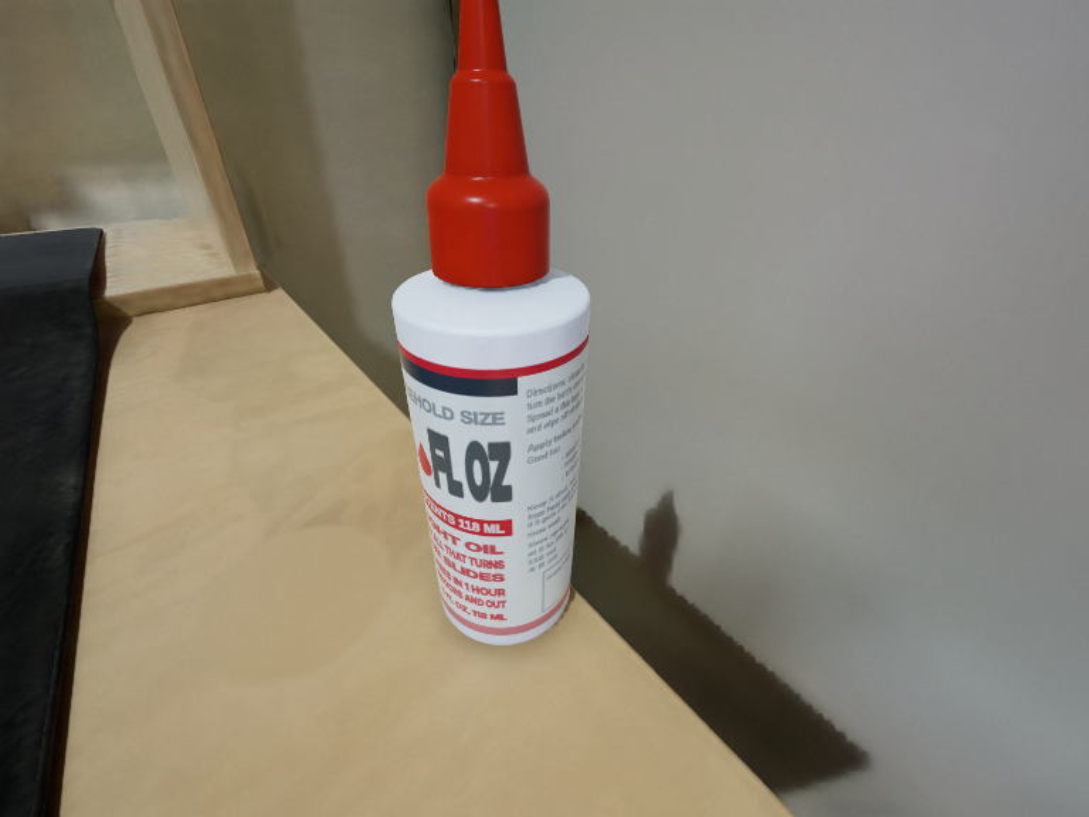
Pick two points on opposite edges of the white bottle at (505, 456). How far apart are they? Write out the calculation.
Physical size ≈ 3.8 cm
Endpoints: (416, 458), (579, 456)
Size in the image = √((579 - 416)² + (458 - 456)²) = 163 px
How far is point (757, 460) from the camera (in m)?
0.480
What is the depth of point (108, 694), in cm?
12.7
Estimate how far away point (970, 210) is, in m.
0.296
